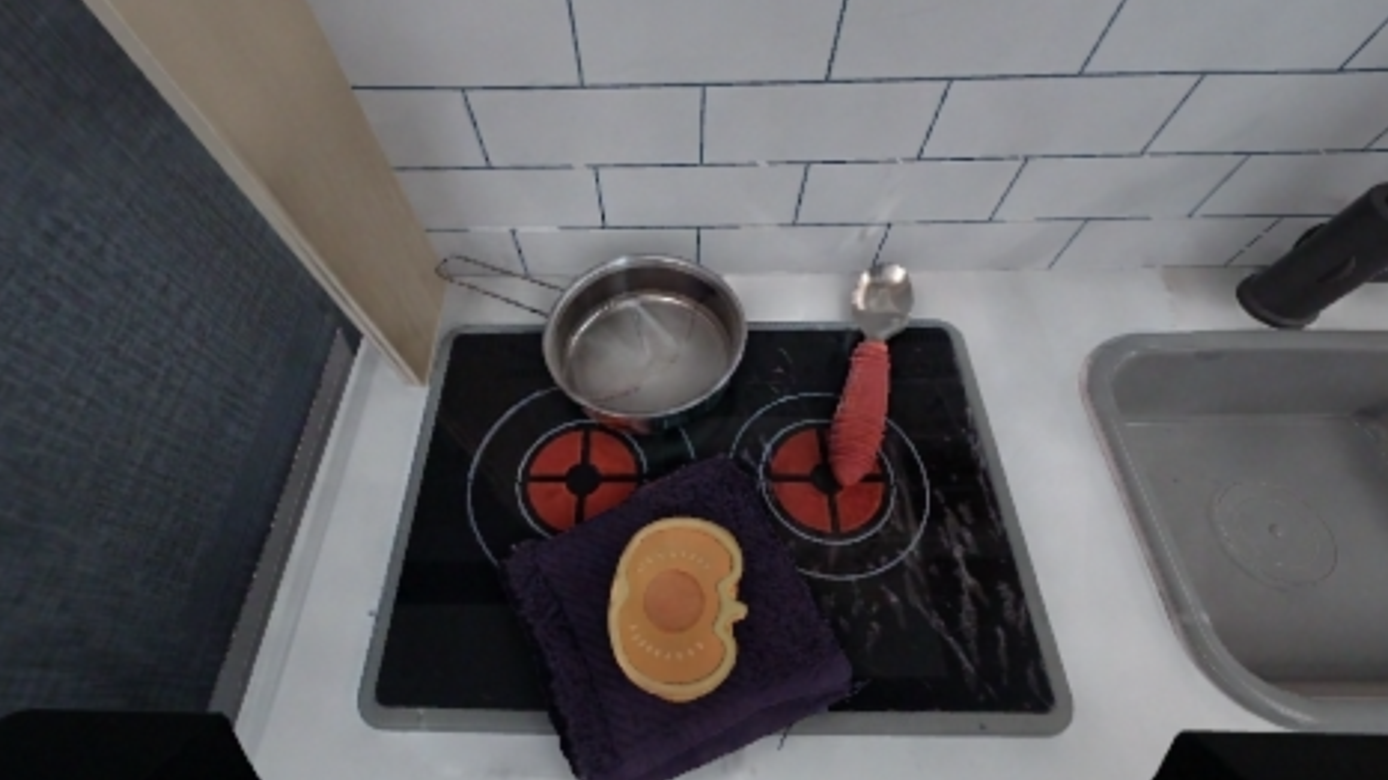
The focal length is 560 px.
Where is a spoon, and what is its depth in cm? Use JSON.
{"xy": [859, 448], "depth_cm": 25.3}
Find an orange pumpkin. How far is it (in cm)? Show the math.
Pixel: (650, 608)
Edge pixels: (656, 696), (698, 518)
Span in the image = √((698 - 656)² + (696 - 518)²) = 183 px
Real span ≈ 6.2 cm
Depth = focal length × real span / span in the image = 560 × 6.2 / 183 = 19.0 cm
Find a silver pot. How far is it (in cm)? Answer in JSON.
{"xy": [641, 379], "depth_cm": 28.8}
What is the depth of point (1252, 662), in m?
0.28
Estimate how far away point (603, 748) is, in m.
0.20
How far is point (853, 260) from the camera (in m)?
0.32
